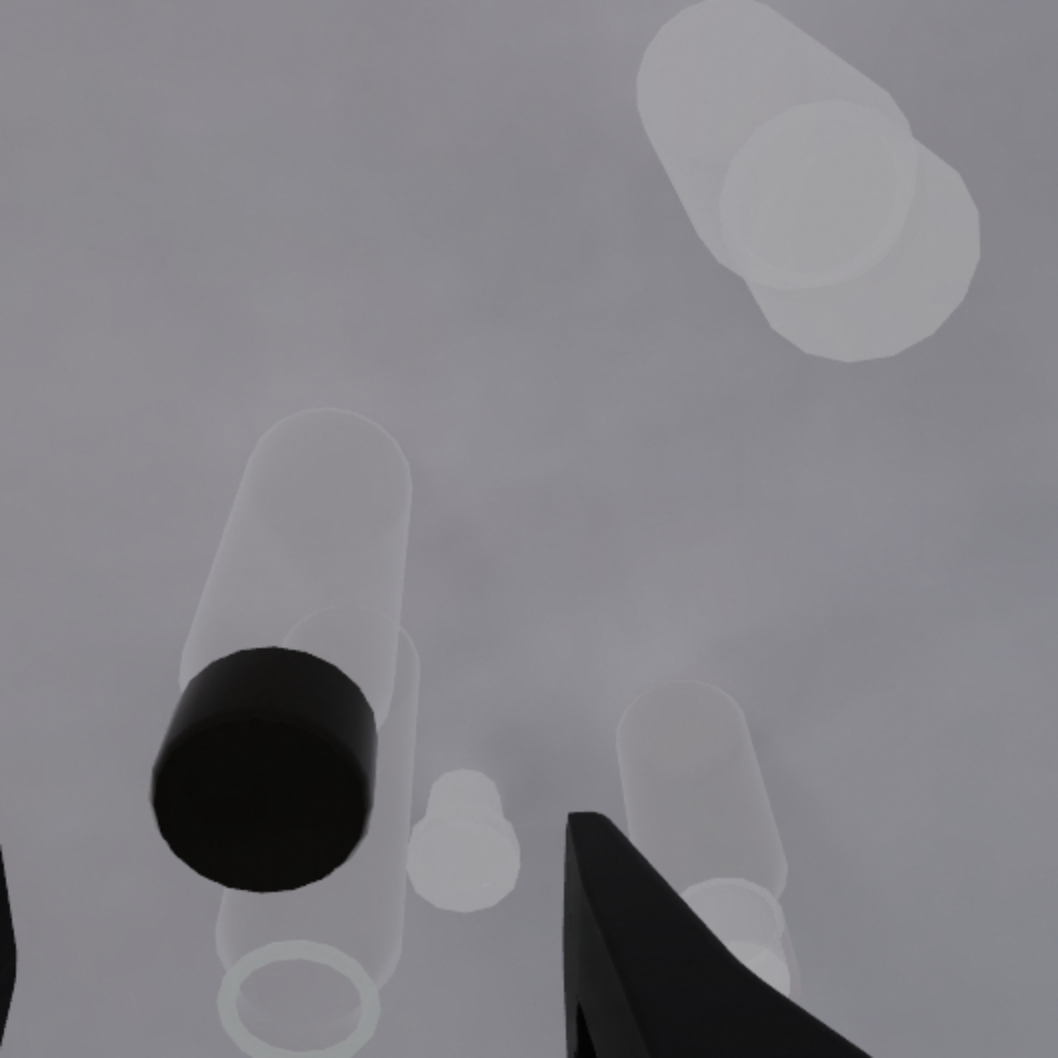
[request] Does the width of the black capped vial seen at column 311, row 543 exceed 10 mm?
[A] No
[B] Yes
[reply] B
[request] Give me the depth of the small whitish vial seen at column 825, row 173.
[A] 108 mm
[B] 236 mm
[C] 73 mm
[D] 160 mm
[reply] A
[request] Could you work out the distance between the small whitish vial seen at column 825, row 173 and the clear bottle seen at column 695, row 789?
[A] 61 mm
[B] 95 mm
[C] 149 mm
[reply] B
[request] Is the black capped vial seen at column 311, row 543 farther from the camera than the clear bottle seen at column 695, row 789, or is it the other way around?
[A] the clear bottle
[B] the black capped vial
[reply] A
